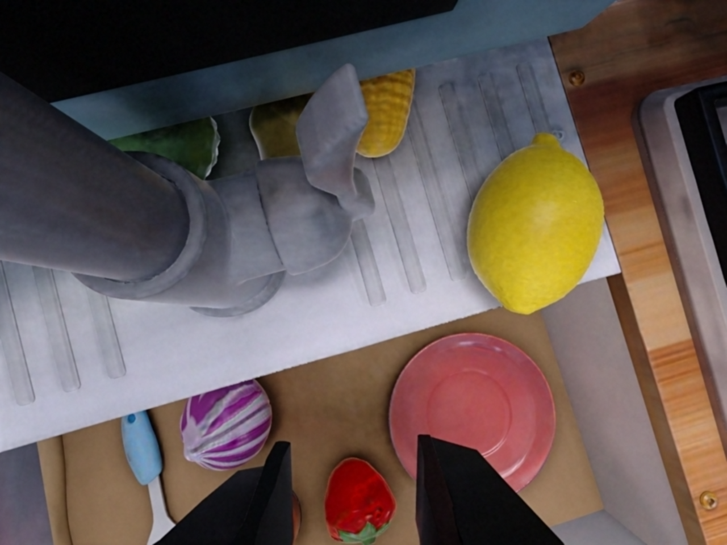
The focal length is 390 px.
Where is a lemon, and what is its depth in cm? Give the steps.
Position in the image: (542, 194)
Opposite edges: (487, 178), (583, 274)
Span in the image = √((583 - 487)² + (274 - 178)²) = 136 px
Actual span ≈ 4.6 cm
Depth = focal length · actual span / span in the image = 390 · 4.6 / 136 = 13.2 cm
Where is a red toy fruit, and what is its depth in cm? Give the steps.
Position in the image: (351, 489)
Opposite edges: (325, 495), (395, 509)
Span in the image = √((395 - 325)² + (509 - 495)²) = 71 px
Actual span ≈ 3.9 cm
Depth = focal length · actual span / span in the image = 390 · 3.9 / 71 = 21.4 cm
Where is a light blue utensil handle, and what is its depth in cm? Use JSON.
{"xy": [137, 424], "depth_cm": 24.0}
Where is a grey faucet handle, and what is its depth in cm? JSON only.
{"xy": [303, 196], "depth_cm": 10.5}
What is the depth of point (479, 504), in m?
0.062
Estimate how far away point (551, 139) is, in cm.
14.2
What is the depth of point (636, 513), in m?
0.209
